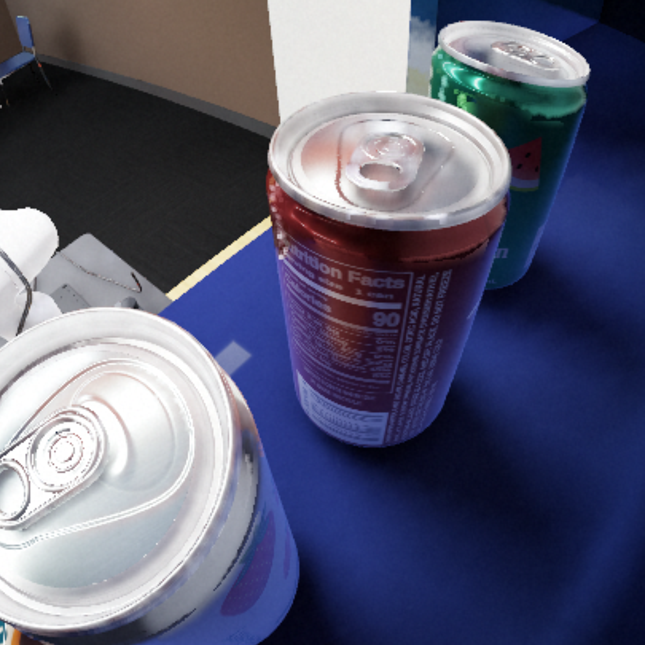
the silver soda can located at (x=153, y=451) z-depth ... 67 millimetres
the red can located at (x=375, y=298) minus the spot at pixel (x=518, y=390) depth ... -80 millimetres
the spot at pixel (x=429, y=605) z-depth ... 139 millimetres
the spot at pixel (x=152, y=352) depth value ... 80 millimetres
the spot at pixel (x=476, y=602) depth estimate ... 139 millimetres
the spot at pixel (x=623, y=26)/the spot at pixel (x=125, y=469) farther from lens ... the spot at pixel (x=623, y=26)
